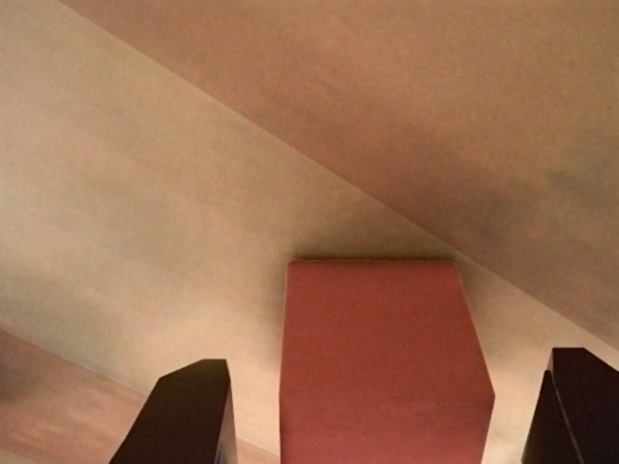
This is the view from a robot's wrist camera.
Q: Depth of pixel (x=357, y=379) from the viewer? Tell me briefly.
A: 9.5 cm.
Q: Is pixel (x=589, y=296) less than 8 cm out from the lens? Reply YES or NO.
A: NO
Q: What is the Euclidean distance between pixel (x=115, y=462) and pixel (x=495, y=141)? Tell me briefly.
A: Roughly 6.9 cm.
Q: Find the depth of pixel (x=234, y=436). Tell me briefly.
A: Pixel (x=234, y=436) sits about 10.6 cm away.
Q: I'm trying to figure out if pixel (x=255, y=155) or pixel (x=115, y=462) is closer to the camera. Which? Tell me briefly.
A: Pixel (x=115, y=462) is closer.
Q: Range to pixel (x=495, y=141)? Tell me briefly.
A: I'd estimate 10.7 cm.
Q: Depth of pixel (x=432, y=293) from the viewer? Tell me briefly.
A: That's 11.0 cm.
